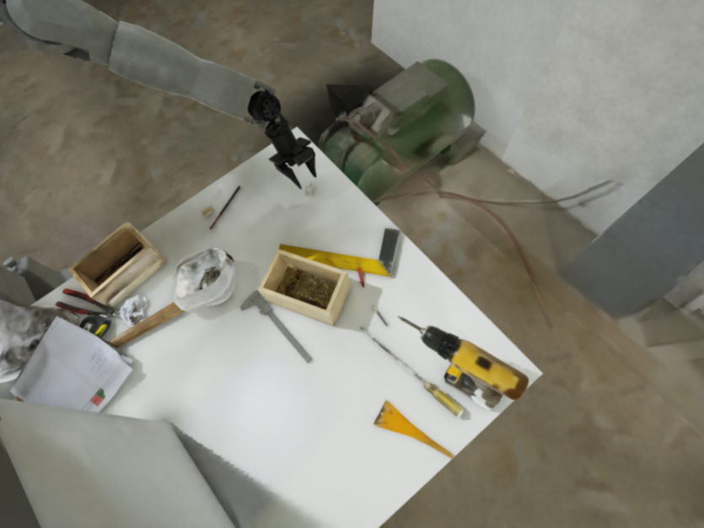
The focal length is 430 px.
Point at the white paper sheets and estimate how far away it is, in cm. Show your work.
Location: (72, 369)
Edges: (32, 349), (97, 394)
Apparent size = sqrt((97 - 32)^2 + (394 - 349)^2) = 79 px
Real size: about 19.1 cm
Distance = focal length * real size / apparent size = 430 * 19.1 / 79 = 104.0 cm
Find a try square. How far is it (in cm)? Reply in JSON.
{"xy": [327, 259], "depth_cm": 110.1}
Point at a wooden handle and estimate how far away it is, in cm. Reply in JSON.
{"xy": [150, 320], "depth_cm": 105.2}
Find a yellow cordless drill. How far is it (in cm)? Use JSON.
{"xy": [464, 371], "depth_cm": 79.6}
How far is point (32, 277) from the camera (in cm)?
148.8
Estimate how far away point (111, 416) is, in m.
0.771
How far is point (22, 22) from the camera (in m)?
0.751
